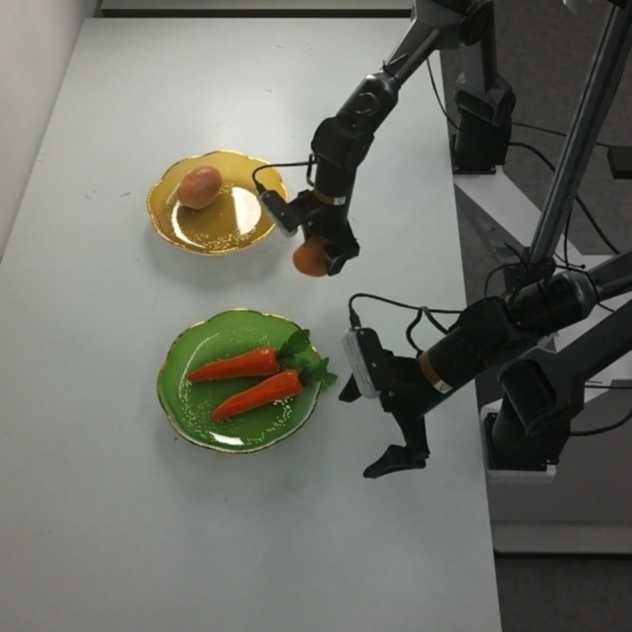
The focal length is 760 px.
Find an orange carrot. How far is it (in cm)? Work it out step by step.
Pixel: (251, 398)
Endpoints: (215, 410), (327, 371)
Apparent size = √((327 - 215)² + (410 - 371)²) = 119 px
Actual size ≈ 17.5 cm
Distance = focal length · actual size / apparent size = 760 · 17.5 / 119 = 111.8 cm
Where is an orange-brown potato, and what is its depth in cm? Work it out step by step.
Pixel: (200, 182)
Endpoints: (182, 204), (218, 169)
Apparent size = √((218 - 182)² + (204 - 169)²) = 50 px
Actual size ≈ 9.2 cm
Distance = focal length · actual size / apparent size = 760 · 9.2 / 50 = 139.8 cm
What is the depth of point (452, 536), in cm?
102.4
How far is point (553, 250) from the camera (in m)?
1.189
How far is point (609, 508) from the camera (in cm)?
160.2
